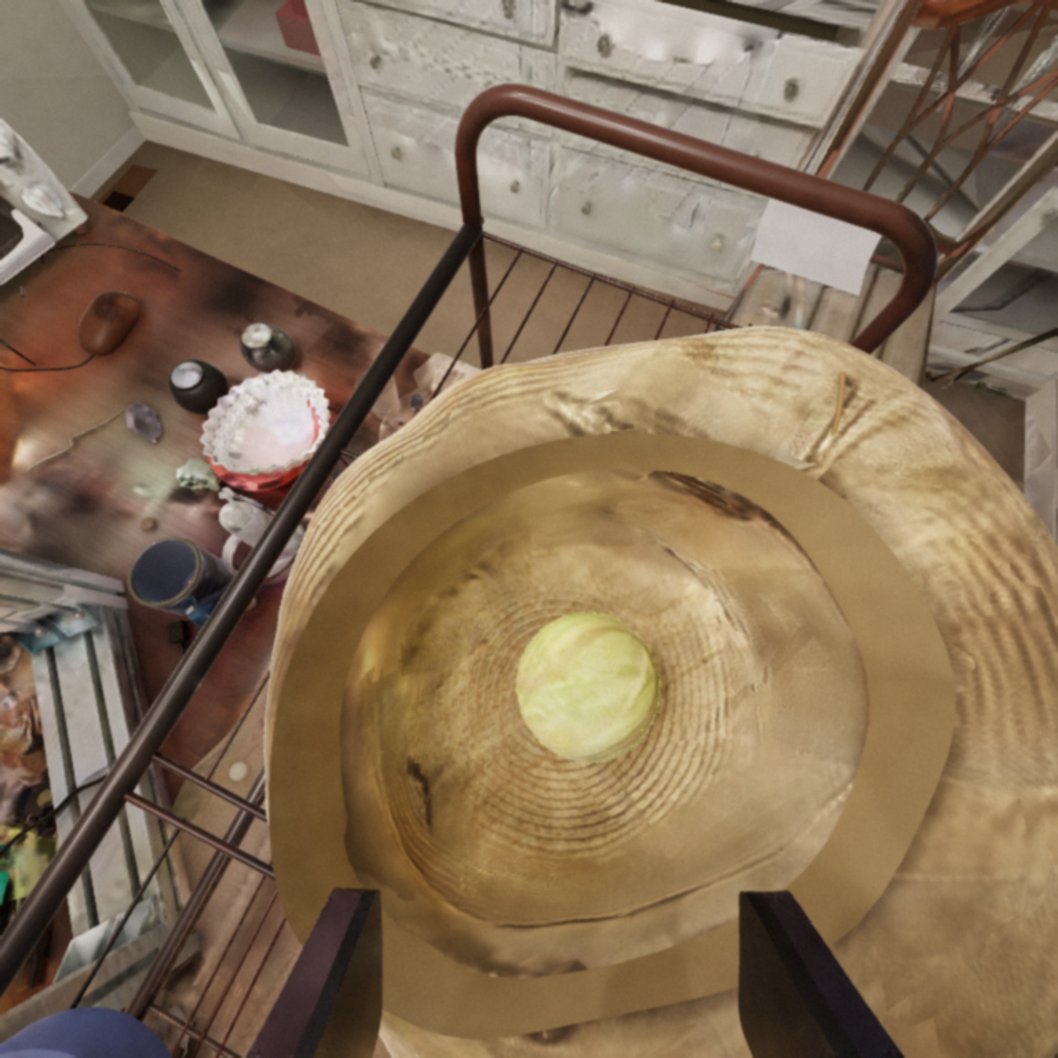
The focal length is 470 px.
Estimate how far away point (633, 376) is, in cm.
17.4
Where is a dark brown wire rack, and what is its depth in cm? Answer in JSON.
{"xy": [776, 175], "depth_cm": 24.2}
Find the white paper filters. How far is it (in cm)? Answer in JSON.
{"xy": [261, 434], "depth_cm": 62.3}
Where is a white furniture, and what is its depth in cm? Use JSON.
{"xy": [448, 58], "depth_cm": 131.6}
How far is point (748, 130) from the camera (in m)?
1.212
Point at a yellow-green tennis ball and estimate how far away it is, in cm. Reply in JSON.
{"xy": [601, 701], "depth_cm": 18.2}
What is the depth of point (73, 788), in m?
0.480
